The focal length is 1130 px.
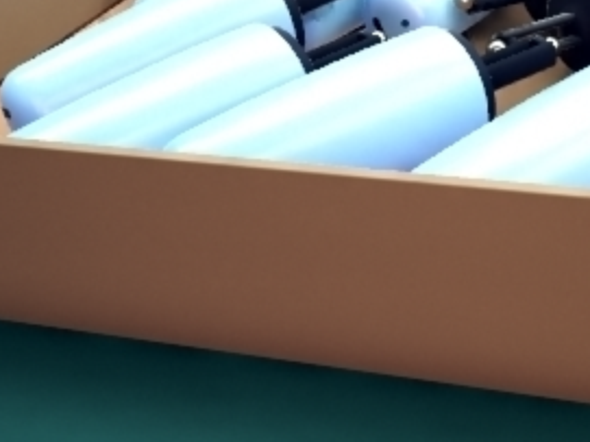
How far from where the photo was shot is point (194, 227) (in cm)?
25.9

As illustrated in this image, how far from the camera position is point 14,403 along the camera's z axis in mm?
272

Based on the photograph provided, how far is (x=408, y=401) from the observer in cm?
25.4

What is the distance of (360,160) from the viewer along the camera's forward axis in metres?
0.308

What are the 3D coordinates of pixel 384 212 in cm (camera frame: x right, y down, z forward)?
(1.9, -0.2, 23.6)

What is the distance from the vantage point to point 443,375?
0.256m

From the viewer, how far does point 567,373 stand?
0.793ft

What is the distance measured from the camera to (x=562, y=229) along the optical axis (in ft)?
0.727

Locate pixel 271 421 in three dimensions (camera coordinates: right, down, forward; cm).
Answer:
(-0.5, 4.5, 25.4)

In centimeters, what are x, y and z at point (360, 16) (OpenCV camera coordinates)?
(2.5, -7.7, 42.9)

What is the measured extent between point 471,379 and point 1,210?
119 mm

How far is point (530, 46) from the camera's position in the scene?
1.154 ft

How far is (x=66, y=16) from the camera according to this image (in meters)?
0.470
